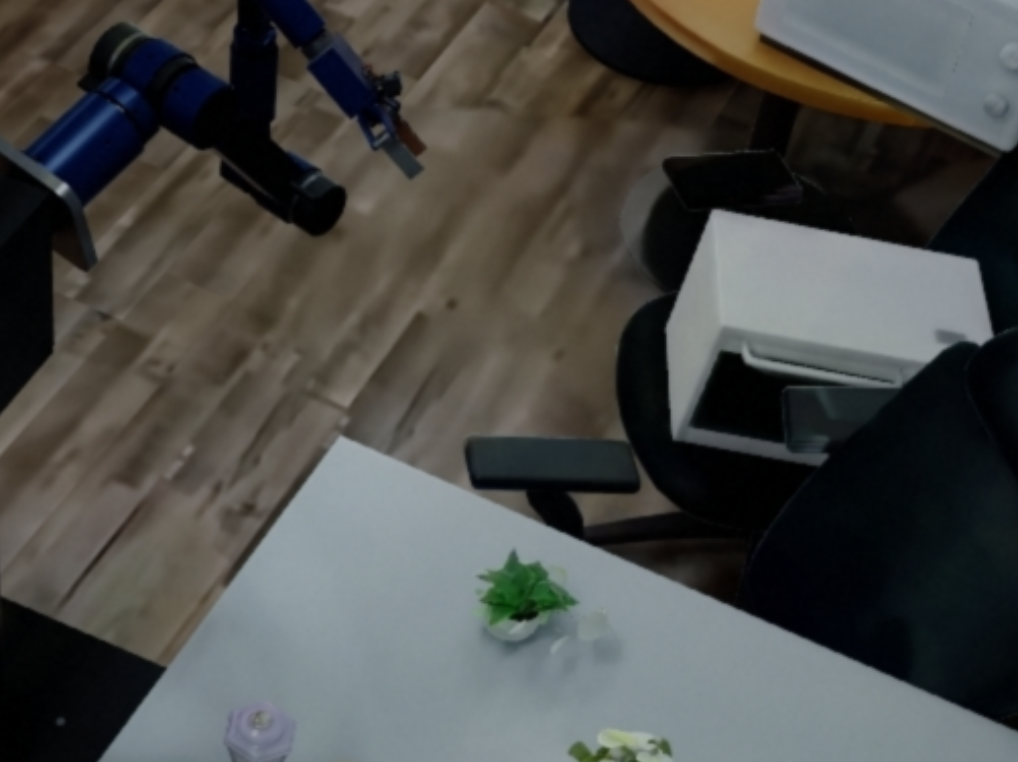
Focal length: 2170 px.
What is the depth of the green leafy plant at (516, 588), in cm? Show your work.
Physical size ≈ 8.6 cm
Edges: (503, 565), (537, 625)
Size in pixels = √((537 - 503)² + (625 - 565)²) = 69 px
Depth = focal length × physical size / size in pixels = 2170 × 8.6 / 69 = 270.5 cm
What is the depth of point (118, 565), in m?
3.596
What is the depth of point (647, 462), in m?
3.281
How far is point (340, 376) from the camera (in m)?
3.969
